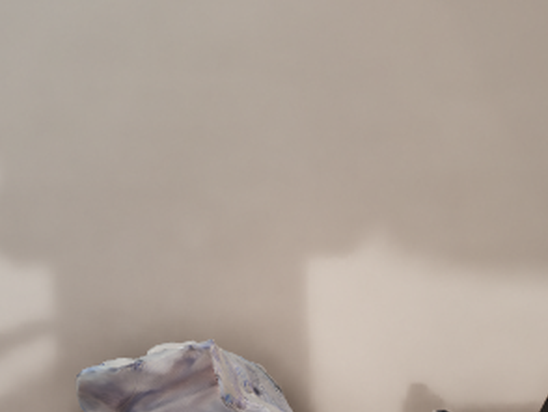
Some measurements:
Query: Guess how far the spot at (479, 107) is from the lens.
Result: 4.9 in
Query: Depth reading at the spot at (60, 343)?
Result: 4.7 in
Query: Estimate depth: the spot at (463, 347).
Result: 4.7 in
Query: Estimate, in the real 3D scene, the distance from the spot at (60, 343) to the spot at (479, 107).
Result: 4.1 in
